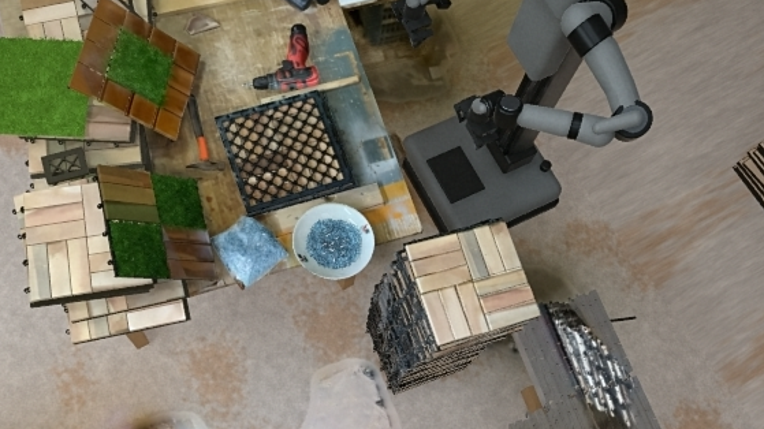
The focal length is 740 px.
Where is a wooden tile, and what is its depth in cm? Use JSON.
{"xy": [477, 298], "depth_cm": 198.7}
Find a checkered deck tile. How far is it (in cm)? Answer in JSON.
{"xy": [151, 252], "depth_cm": 188.2}
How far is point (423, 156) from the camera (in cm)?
281.0
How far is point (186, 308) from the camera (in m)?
1.98
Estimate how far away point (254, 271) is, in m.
2.01
